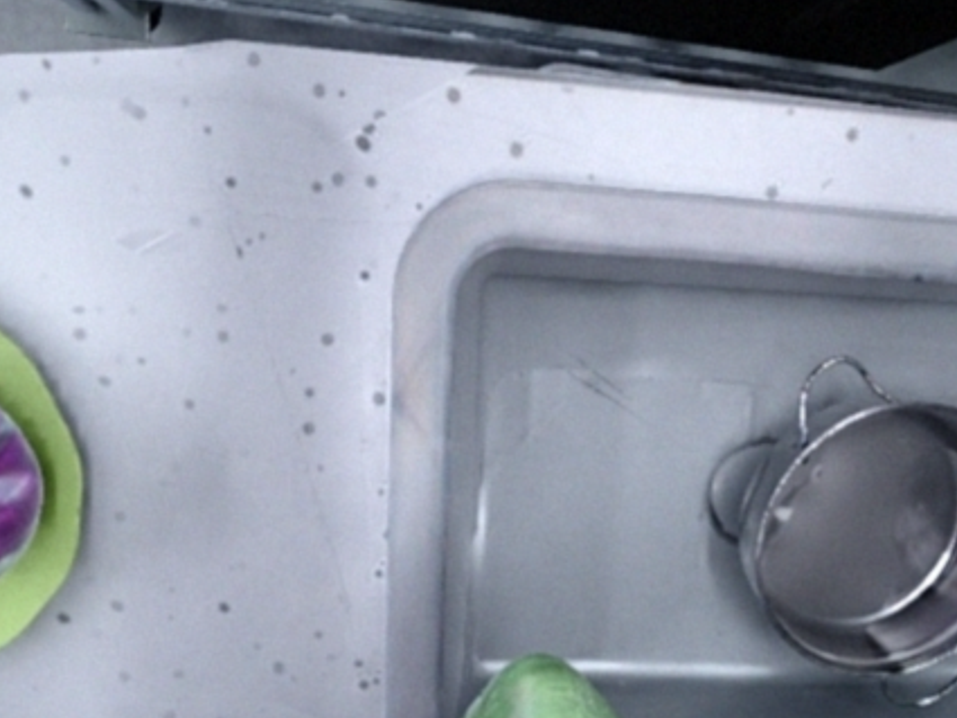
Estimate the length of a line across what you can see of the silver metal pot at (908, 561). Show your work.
True size ≈ 9.5 cm
Edge pixels: (817, 664), (950, 405)
Size in the image = √((950 - 817)² + (664 - 405)²) = 291 px
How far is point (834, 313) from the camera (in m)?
0.257
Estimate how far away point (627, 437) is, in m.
0.261
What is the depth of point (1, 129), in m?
0.161
